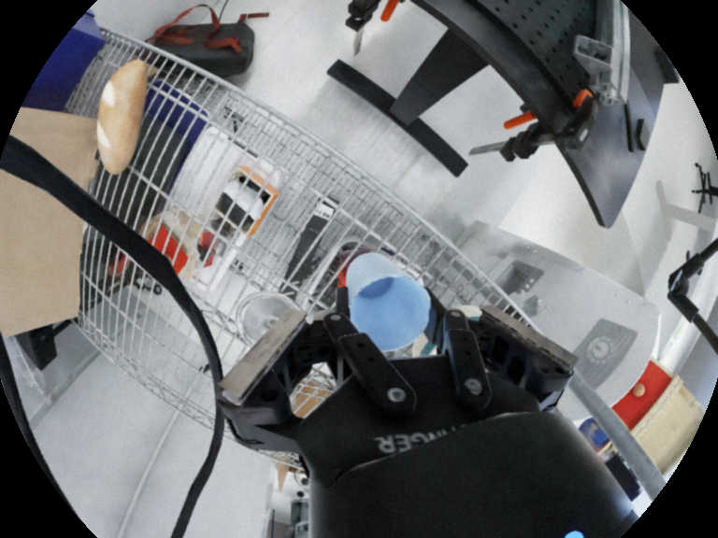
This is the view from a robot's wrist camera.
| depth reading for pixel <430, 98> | 49.4 cm |
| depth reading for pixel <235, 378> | 7.0 cm |
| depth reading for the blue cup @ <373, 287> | 20.4 cm |
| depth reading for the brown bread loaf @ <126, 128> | 17.2 cm |
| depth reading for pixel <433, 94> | 47.0 cm |
